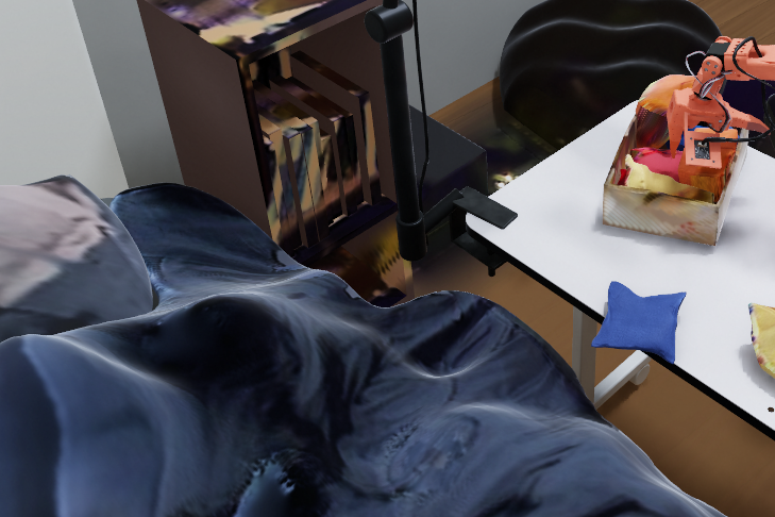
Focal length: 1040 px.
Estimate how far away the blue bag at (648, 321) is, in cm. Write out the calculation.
Actual span ≈ 8.4 cm
Edge pixels: (605, 314), (677, 327)
Apparent span = √((677 − 605)² + (327 − 314)²) = 73 px
Distance = focal length × actual span / apparent span = 1040 × 8.4 / 73 = 119.7 cm
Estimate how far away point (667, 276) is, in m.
1.279
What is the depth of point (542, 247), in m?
1.321
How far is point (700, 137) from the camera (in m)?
1.291
